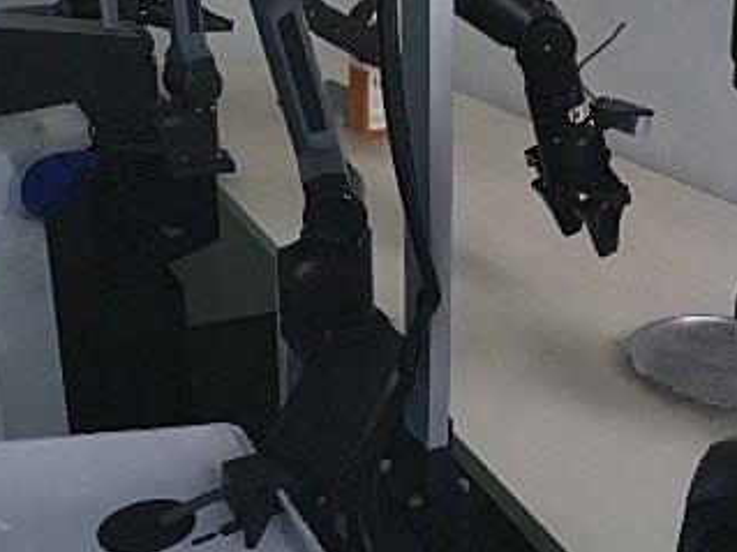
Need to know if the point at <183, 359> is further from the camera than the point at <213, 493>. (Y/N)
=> Y
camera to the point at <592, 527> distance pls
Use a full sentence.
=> In this image, the depth of the point at <592, 527> is roughly 0.76 metres.
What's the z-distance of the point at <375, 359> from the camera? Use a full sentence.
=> Relative to the camera, the point at <375, 359> sits at a depth of 0.98 metres.
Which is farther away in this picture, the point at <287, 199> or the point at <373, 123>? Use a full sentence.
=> Of the two, the point at <287, 199> and the point at <373, 123>, the farther is the point at <373, 123>.
